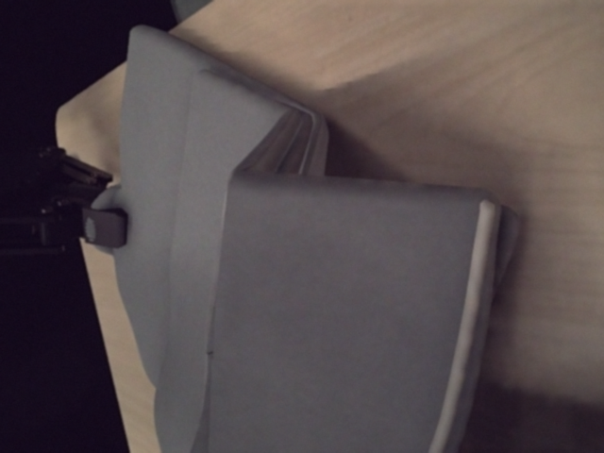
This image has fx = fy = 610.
Q1. closer one? the folded grey sweatpants seen at <258, 288> / pixel <396, 26>
A1. the folded grey sweatpants seen at <258, 288>

Q2. Need depth of pixel <63, 73> from the camera. [millimetres]
A2. ~1304mm

Q3. What's the distance from my viewpoint to pixel <59, 419>? [millimetres]
A3. ~1161mm

Q4. what is distance of pixel <12, 335> to the camera
[millimetres]
A4. ~1129mm

Q5. Report the point-to-point distance between pixel <432, 160> and the folded grey sweatpants seen at <258, 288>. [millimetres]
A5. ~58mm

Q6. Who's farther from the camera here, pixel <408, 303> or pixel <432, 160>?
A6. pixel <432, 160>

Q7. Give me the depth of pixel <581, 360>. [millimetres]
A7. ~134mm

